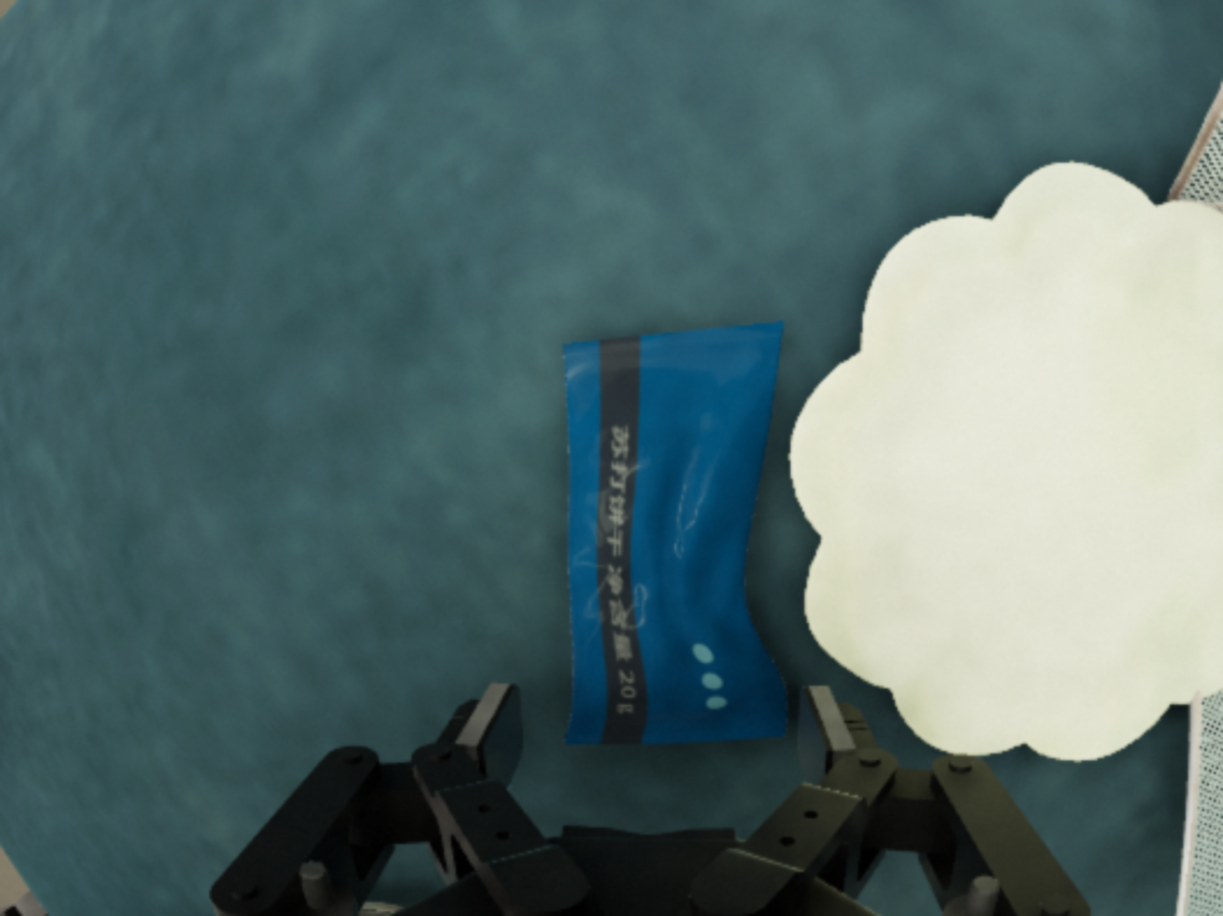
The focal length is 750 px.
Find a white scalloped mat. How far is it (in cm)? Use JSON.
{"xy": [1082, 354], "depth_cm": 18.7}
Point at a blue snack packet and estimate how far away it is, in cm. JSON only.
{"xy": [633, 661], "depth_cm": 18.3}
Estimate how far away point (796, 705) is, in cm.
19.7
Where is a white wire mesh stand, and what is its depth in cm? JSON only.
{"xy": [1175, 196], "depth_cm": 17.9}
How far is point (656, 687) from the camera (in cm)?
18.3
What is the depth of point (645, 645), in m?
0.183
